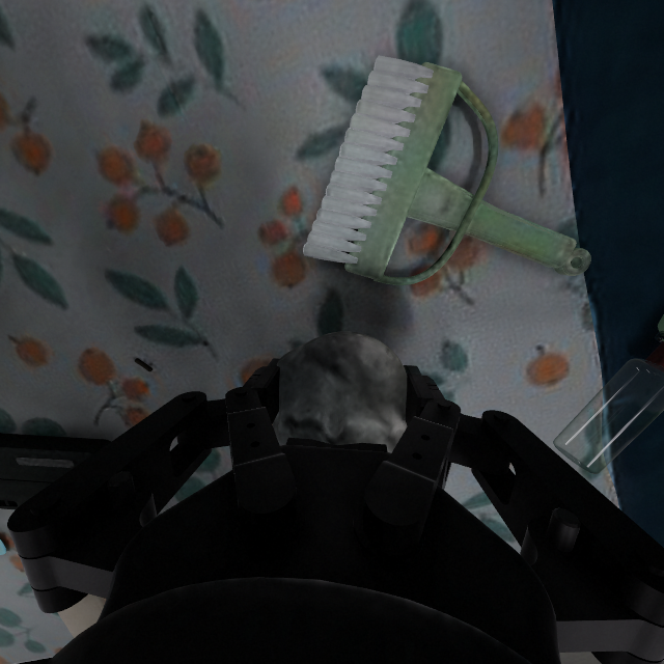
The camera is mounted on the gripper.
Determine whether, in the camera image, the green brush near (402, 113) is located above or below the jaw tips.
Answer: The green brush near (402, 113) appears above the jaw tips in the camera image.
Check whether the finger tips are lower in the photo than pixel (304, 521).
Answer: No.
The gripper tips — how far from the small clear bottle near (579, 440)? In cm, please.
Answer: The small clear bottle near (579, 440) is 15.7 centimetres away.
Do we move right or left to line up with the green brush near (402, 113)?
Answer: Right, I think.
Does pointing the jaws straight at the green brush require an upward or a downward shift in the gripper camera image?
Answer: Up, in the camera frame.
